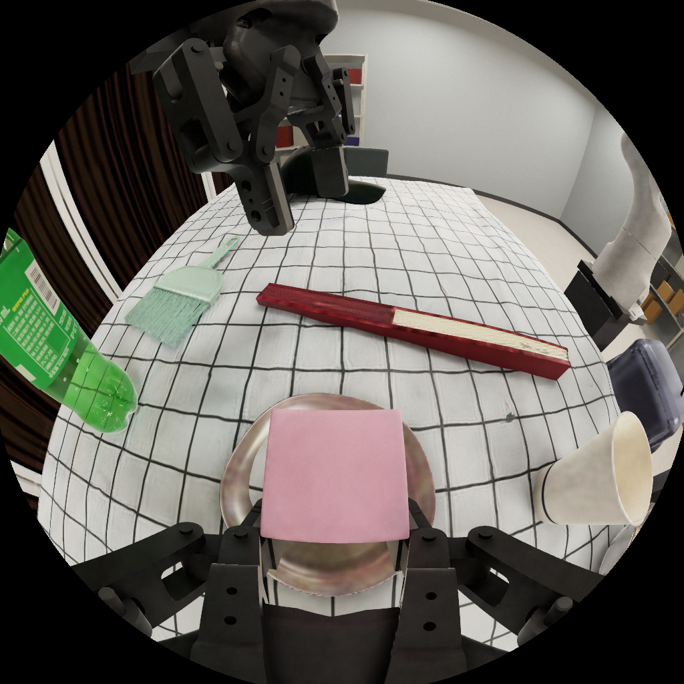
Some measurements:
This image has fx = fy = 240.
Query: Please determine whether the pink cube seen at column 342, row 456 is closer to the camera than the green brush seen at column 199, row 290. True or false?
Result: True.
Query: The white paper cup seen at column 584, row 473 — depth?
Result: ~7.9 centimetres.
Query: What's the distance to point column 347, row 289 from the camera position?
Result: ~25.2 centimetres.
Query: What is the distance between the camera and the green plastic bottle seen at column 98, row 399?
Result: ~11.3 centimetres.
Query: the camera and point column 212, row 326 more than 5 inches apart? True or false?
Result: True.
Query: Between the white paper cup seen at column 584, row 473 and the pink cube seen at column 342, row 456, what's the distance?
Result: ~15.5 centimetres.
